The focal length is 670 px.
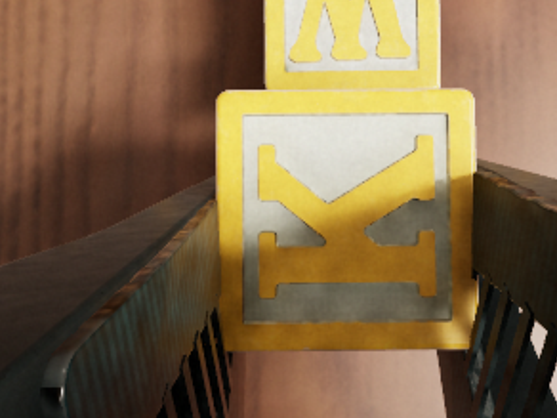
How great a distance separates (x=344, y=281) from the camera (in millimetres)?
75

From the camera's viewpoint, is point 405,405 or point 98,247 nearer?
point 98,247

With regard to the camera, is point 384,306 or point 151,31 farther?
point 151,31

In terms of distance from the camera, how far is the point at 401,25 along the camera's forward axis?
0.361 ft

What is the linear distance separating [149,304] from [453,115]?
0.139 feet

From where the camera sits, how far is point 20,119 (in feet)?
0.473

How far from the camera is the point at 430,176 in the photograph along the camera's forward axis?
7.5 cm

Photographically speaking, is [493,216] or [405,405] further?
[405,405]

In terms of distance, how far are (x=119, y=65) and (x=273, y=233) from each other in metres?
0.082

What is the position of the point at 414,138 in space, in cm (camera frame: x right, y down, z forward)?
(1.6, -0.8, 7.5)

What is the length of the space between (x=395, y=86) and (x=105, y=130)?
0.215 ft

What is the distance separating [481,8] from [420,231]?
0.083 meters

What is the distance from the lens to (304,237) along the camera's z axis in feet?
0.250

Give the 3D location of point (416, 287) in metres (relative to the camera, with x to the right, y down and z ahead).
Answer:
(0.016, 0.009, 0.076)

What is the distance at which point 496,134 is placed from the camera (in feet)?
0.457

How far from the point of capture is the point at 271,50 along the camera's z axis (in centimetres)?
11.0

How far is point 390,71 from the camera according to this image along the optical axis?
11.0 cm
